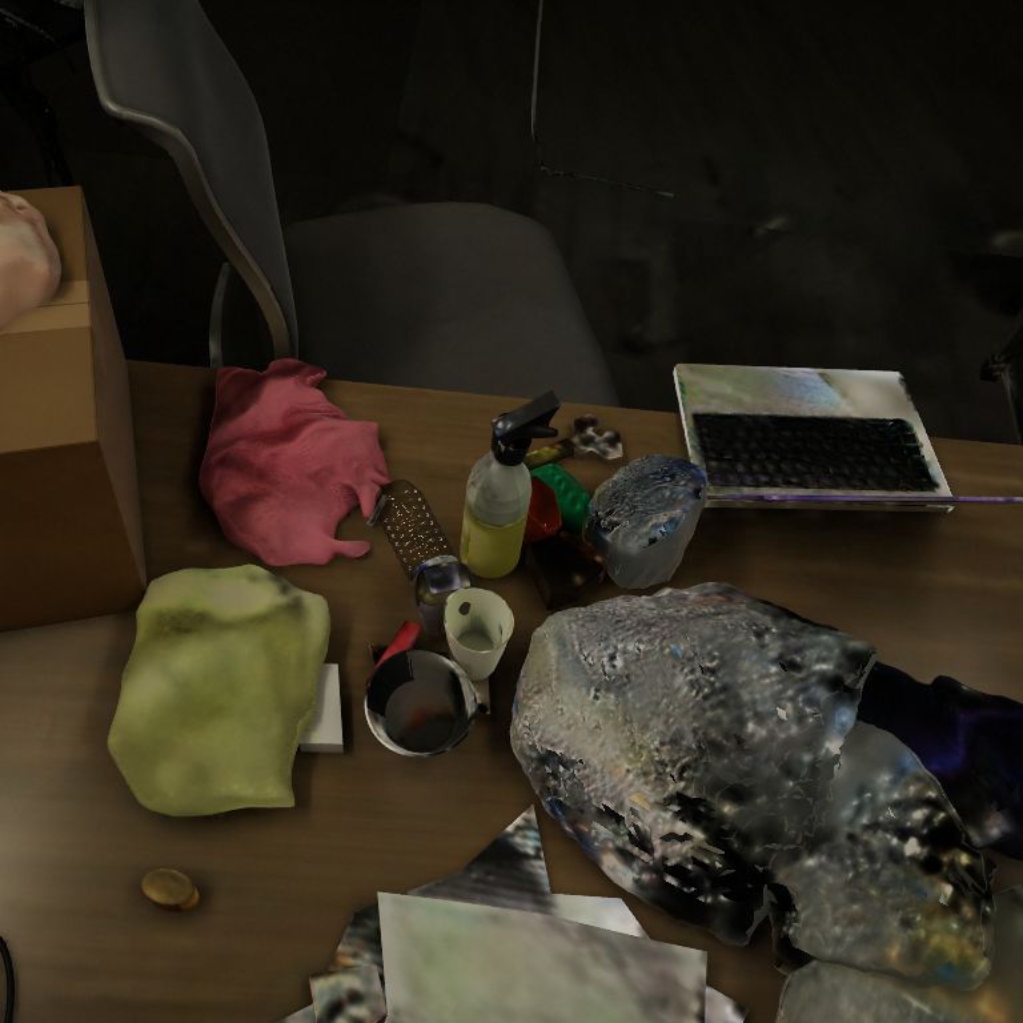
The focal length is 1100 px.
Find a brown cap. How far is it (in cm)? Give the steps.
Location: (184, 895)
Edges: (150, 871), (189, 909)
Apparent size = sqrt((189 - 150)^2 + (909 - 871)^2) = 54 px
Real size: about 4.7 cm
Distance = focal length * real size / apparent size = 1100 * 4.7 / 54 = 95.7 cm
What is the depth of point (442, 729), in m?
1.064
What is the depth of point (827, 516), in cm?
128.9
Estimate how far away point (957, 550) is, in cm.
127.6
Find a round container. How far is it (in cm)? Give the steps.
Location: (397, 695)
Edges: (364, 702), (476, 702)
Apparent size = 476 - 364 = 112 px
Real size: about 10.4 cm
Distance = focal length * real size / apparent size = 1100 * 10.4 / 112 = 102.1 cm
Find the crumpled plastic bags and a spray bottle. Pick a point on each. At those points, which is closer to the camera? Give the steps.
Crumpled plastic bags: pixel (707, 747), depth: about 96.3 cm
Spray bottle: pixel (498, 544), depth: about 113.2 cm
Compare the depths: 96.3 < 113.2
Answer: crumpled plastic bags
